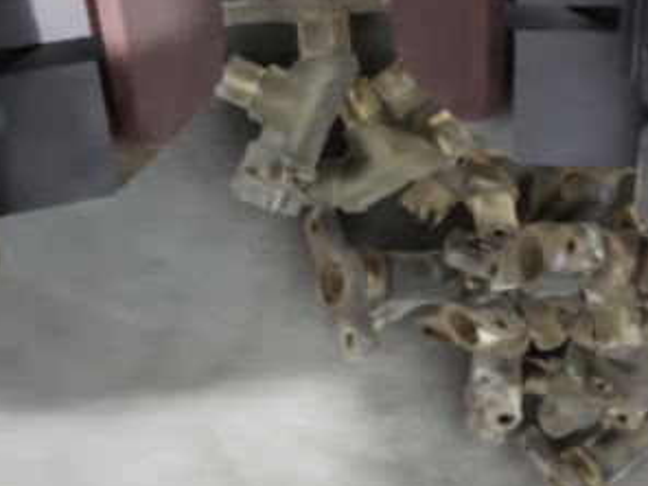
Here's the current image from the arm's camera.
The point at [478, 408] lies at a distance from the valve near [539, 259] of about 2.7 inches.
The image puts the valve near [539, 259] at a depth of 8.5 inches.
How much farther the point at [128, 217] is than the point at [579, 125] from the camera: 4.8 inches.
Given the point at [495, 379] and the point at [270, 86], the farther one from the lens is the point at [495, 379].
The estimated depth of the point at [585, 58] from the camera is 4.2 inches.
Along the camera's viewing axis, the point at [478, 408] is 10.6 inches out.
